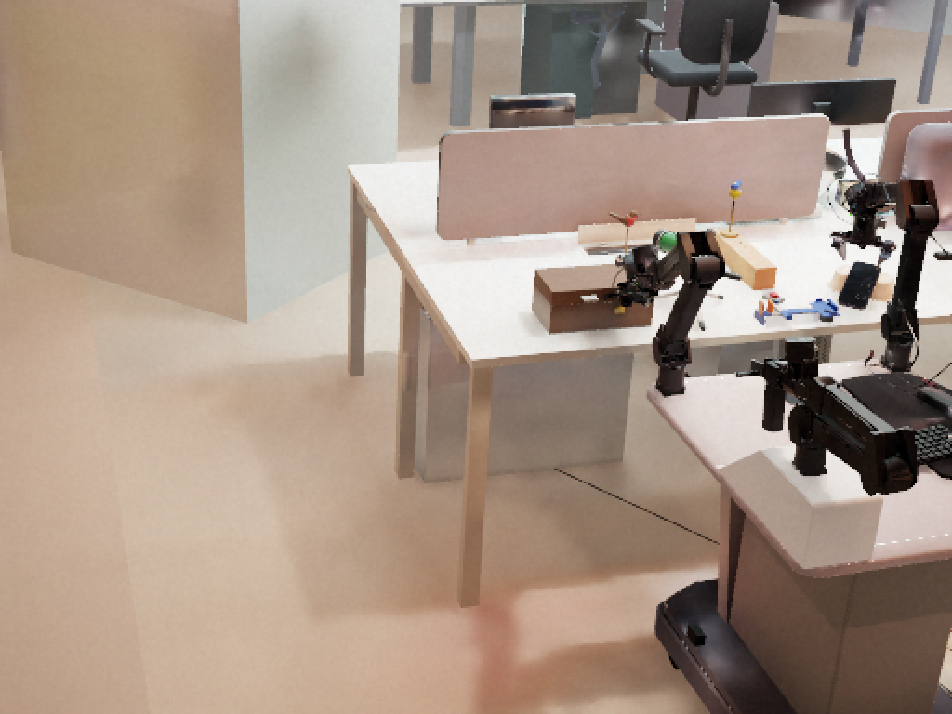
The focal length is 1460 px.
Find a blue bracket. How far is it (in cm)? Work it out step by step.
Position in the image: (828, 305)
Edges: (753, 312), (838, 309)
Span in pixels = √((838 − 753)² + (312 − 309)²) = 85 px
True span ≈ 23.1 cm
Depth = focal length × true span / span in pixels = 1460 × 23.1 / 85 = 396.8 cm
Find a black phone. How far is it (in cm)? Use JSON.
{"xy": [858, 276], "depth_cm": 396.7}
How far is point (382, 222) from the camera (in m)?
4.337
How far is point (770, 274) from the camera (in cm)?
397.8
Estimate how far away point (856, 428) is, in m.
2.649
